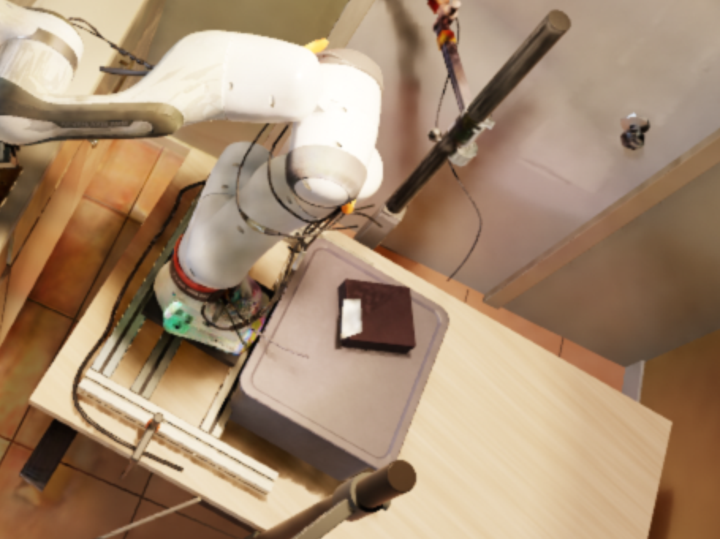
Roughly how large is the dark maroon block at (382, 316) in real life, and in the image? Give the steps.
Physical size ≈ 13.9 cm
Edge pixels: (338, 312), (412, 320)
Size in pixels = √((412 - 338)² + (320 - 312)²) = 74 px
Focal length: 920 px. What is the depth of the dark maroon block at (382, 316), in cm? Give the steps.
Depth = focal length × physical size / size in pixels = 920 × 13.9 / 74 = 172.8 cm
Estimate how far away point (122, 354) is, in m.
1.670
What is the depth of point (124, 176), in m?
2.747
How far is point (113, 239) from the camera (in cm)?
264.8
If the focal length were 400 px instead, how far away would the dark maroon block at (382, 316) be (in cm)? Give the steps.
Depth = focal length × physical size / size in pixels = 400 × 13.9 / 74 = 75.1 cm
